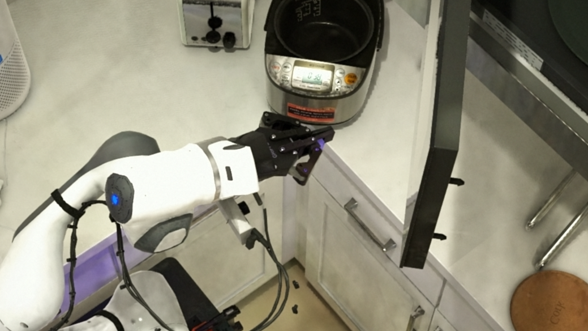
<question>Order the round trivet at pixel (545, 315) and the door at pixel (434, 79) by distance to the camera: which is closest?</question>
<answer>The door.</answer>
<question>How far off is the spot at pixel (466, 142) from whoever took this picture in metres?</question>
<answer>About 2.31m.</answer>
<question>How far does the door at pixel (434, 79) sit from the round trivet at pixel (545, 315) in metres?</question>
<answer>About 0.94m.</answer>
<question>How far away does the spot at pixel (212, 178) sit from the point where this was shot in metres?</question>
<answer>About 1.46m.</answer>
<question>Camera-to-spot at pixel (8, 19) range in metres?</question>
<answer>About 2.17m.</answer>
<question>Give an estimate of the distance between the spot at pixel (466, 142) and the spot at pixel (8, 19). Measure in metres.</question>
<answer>About 0.99m.</answer>
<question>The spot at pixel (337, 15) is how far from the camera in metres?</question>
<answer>About 2.38m.</answer>
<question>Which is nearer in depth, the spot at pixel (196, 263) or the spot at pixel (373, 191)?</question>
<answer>The spot at pixel (373, 191).</answer>
